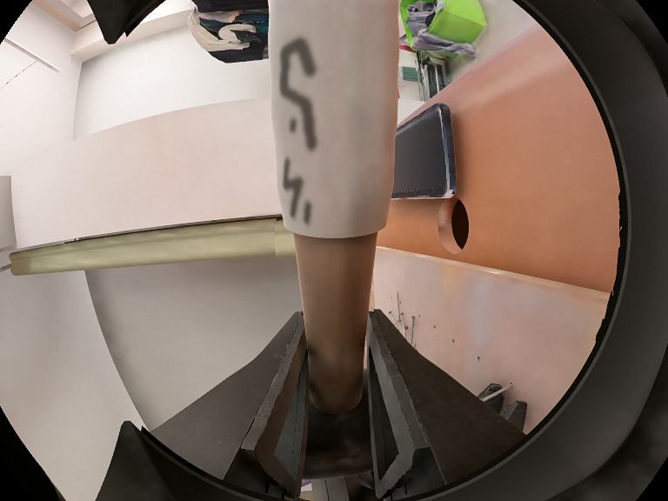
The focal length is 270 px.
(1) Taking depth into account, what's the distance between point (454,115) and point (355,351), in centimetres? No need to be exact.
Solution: 20 centimetres
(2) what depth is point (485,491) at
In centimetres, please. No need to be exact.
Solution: 1 centimetre
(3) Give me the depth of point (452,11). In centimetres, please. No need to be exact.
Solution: 72 centimetres
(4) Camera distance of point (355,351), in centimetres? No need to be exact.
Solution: 8 centimetres
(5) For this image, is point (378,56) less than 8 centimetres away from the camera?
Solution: Yes
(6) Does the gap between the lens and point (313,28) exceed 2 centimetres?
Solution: Yes
